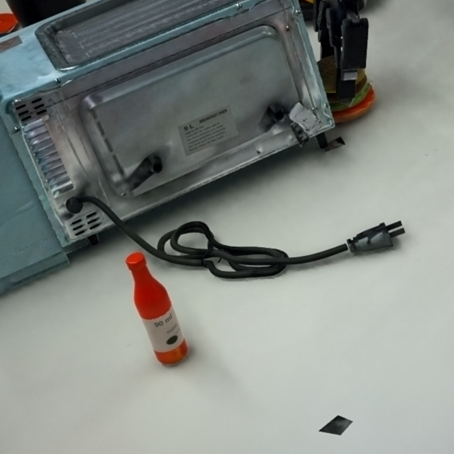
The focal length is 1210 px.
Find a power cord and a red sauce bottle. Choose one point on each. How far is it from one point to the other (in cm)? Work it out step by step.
Power cord: at (292, 260), depth ~ 117.7 cm
Red sauce bottle: at (174, 347), depth ~ 109.4 cm
Offset in the image plane ~ 12.6 cm
Depth offset = 117.7 - 109.4 = 8.3 cm
Distance = sqrt(offset in the image plane**2 + depth offset**2) = sqrt(12.6**2 + 8.3**2) = 15.1 cm
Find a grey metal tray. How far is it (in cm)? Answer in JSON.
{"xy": [67, 48], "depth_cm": 127.7}
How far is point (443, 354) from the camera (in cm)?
102.6
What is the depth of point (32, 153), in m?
1.22
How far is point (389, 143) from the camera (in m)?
1.34
